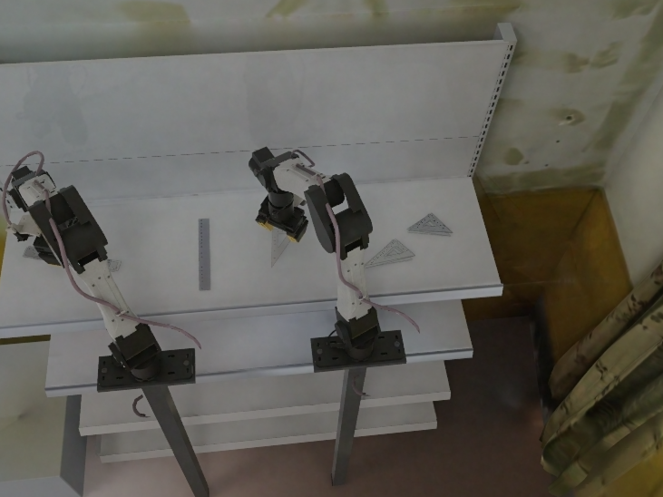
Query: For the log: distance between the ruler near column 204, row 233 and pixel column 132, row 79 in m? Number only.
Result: 0.44
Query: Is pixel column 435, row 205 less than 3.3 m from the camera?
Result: yep
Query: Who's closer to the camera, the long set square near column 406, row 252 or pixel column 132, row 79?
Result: pixel column 132, row 79
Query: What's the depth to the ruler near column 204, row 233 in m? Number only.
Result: 1.78
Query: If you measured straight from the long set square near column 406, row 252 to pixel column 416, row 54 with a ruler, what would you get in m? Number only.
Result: 0.49
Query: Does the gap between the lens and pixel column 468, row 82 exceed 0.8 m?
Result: yep
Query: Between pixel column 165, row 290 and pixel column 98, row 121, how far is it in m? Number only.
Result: 0.42
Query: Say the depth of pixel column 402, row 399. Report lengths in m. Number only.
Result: 2.31
